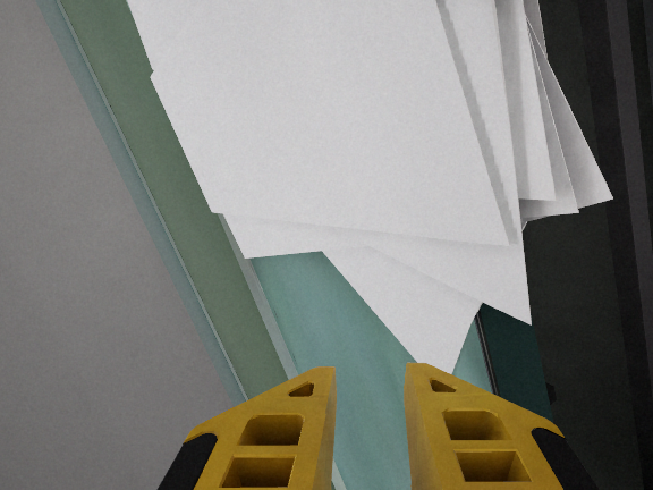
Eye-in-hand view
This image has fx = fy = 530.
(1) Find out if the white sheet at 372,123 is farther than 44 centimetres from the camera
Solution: no
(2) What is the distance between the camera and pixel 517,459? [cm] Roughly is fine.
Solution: approx. 9 centimetres
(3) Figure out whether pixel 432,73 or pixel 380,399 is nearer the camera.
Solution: pixel 432,73
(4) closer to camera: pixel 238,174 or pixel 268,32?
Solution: pixel 268,32
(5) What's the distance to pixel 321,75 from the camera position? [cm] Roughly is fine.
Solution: approx. 20 centimetres
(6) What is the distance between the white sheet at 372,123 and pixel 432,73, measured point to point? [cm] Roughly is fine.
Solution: approx. 4 centimetres
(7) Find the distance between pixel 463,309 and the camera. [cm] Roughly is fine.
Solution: approx. 20 centimetres
